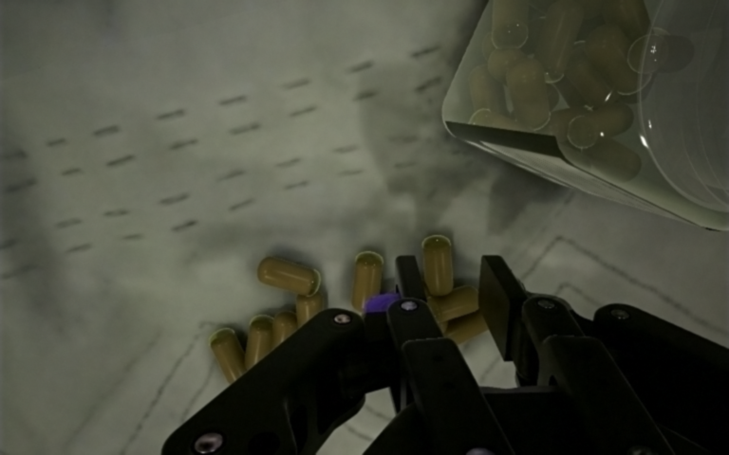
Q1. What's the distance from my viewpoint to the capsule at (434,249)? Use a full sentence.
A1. Looking through the camera, the capsule at (434,249) is about 191 mm away.

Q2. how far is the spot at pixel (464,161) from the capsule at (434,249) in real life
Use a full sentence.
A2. The capsule at (434,249) and the spot at pixel (464,161) sit about 39 mm from each other.

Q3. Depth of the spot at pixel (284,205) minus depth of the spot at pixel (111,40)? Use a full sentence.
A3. The spot at pixel (284,205) is farther from the camera than the spot at pixel (111,40) by 35 mm.

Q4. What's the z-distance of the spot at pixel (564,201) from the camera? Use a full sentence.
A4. Judging by eye, the spot at pixel (564,201) is 194 mm from the camera.

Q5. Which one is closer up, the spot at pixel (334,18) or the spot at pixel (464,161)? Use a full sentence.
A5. Looking at the spot at pixel (334,18) and the spot at pixel (464,161), what sits nearer the lens is the spot at pixel (334,18).

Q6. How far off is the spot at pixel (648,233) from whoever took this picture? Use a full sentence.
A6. The spot at pixel (648,233) lies at roughly 196 mm from the camera.

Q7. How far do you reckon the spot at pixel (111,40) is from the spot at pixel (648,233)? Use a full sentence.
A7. The distance separating the spot at pixel (111,40) and the spot at pixel (648,233) is roughly 228 mm.

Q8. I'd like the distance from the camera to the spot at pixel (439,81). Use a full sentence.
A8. The camera is separated from the spot at pixel (439,81) by 174 mm.

